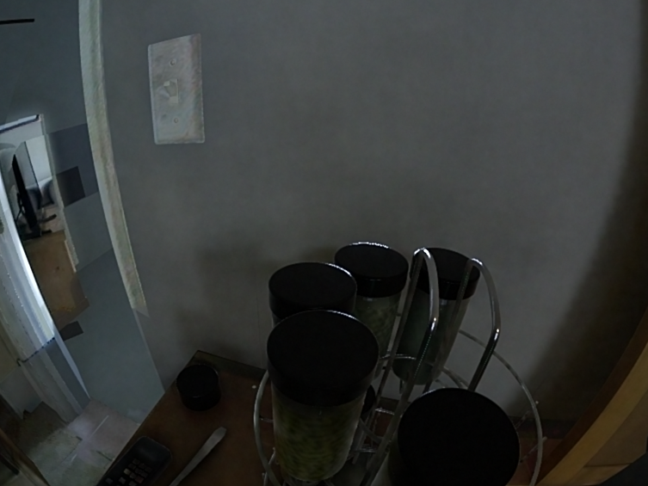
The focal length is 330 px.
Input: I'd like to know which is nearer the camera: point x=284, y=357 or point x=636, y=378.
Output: point x=284, y=357
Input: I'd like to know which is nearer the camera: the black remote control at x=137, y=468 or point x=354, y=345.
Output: point x=354, y=345
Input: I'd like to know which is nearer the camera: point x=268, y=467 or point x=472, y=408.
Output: point x=472, y=408
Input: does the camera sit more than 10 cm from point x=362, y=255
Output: yes
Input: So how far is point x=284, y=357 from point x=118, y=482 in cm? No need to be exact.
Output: 27
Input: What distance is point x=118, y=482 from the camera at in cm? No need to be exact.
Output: 20
